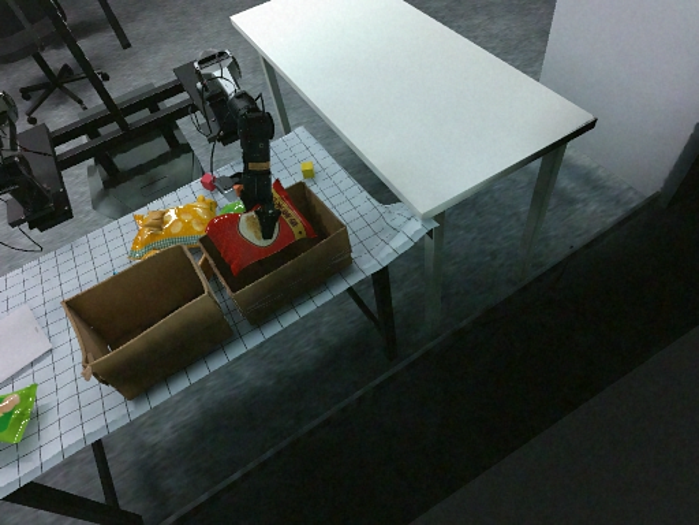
Q: Relative to the camera, is the brown cardboard box at pixel (133, 305) nearer than point (382, 353)? Answer in JSON.
A: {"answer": true}
Q: what is distance of the red snack bag at pixel (245, 234) to the camera
In centimeters, please. Answer in JSON.
A: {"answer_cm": 102.4}
Q: Is point (583, 156) or point (490, 289) the nearer one? Answer in JSON.
A: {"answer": "point (490, 289)"}
Q: Let me check the distance from the brown cardboard box at pixel (133, 305) to the red snack bag at pixel (245, 234). In centimeters, please. Answer in JSON.
A: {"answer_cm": 34.2}
Q: distance camera point (234, 378)
In centimeters, please. Answer in JSON.
A: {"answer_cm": 187.8}
